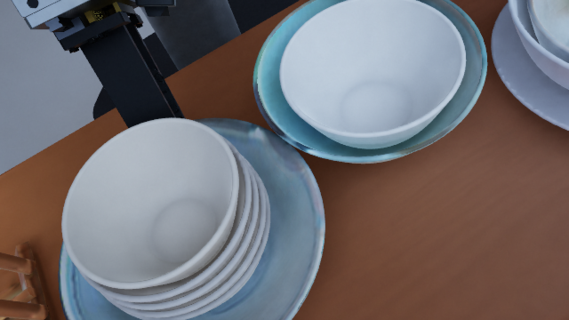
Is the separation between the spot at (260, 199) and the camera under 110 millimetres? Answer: nope
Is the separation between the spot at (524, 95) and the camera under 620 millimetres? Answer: yep
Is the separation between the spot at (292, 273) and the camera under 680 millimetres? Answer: yep
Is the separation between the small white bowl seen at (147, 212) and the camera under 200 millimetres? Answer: nope
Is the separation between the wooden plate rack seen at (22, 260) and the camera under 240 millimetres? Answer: nope
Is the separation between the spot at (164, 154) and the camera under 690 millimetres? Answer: yep
